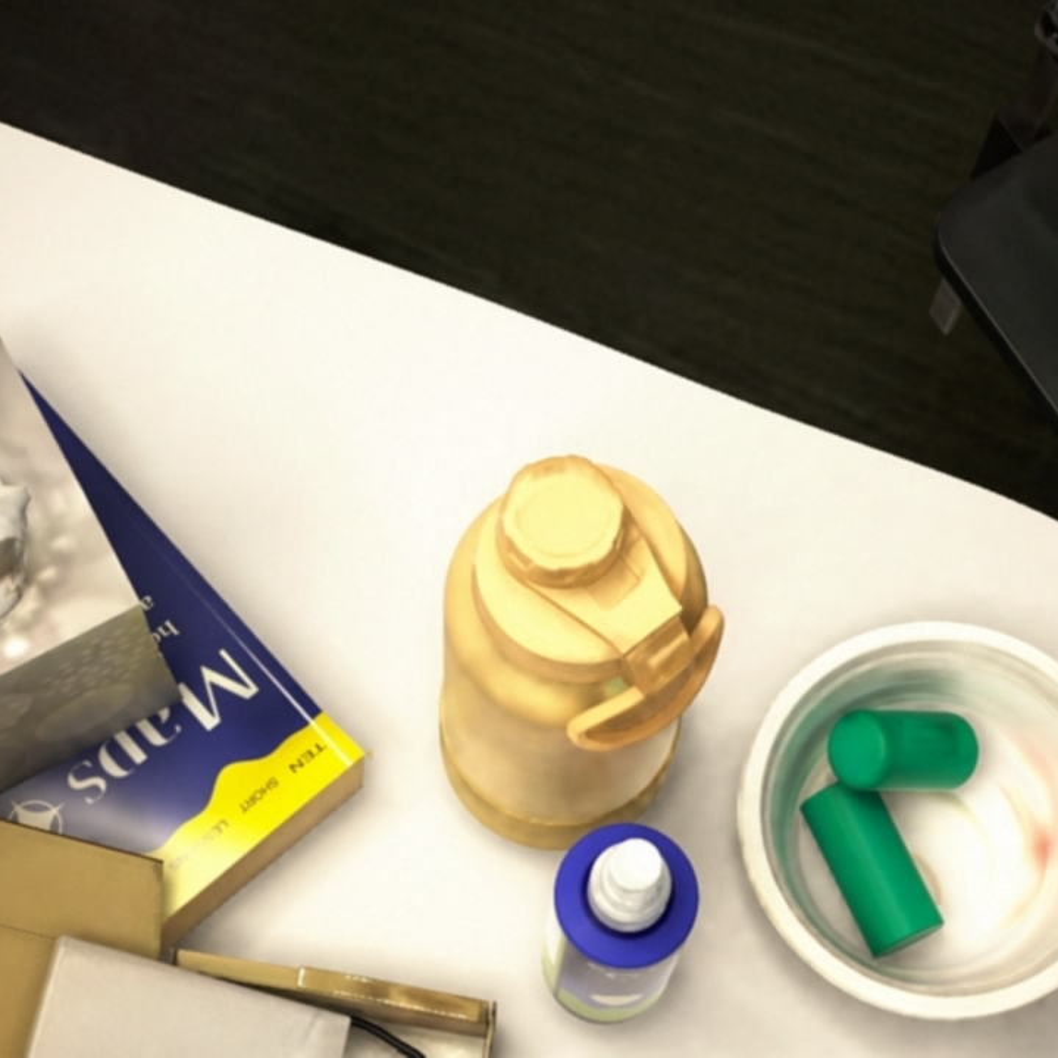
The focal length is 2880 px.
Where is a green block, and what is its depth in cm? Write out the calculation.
Pixel: (872, 895)
Opposite edges: (831, 784), (910, 944)
Size in the image = √((910 - 831)² + (944 - 784)²) = 178 px
Physical size ≈ 6.9 cm
Distance = focal length × physical size / size in the image = 2880 × 6.9 / 178 = 111.6 cm
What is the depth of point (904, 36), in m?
2.145
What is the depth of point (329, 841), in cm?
114.3
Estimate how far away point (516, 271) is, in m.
2.067
